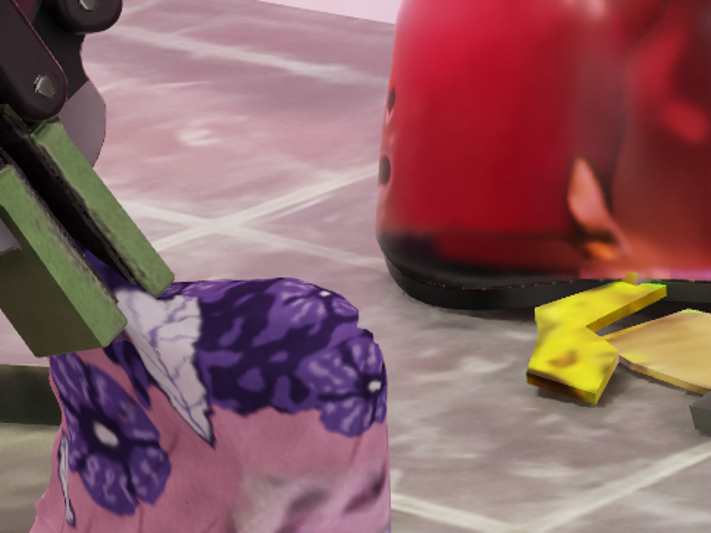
**Give me the depth of the red lantern at pixel (550, 149).**
137.4 cm.

**How far away from the viewer does pixel (633, 200) sit?**
137.0 cm.

**Which has the larger distance to the camera, pixel (122, 467) or pixel (467, 49)?**
Pixel (467, 49).

**Of the two, pixel (688, 273) and pixel (367, 499), which one is farther back?**
Pixel (688, 273).

**Let me know the depth of pixel (154, 339).**
95.6 cm.

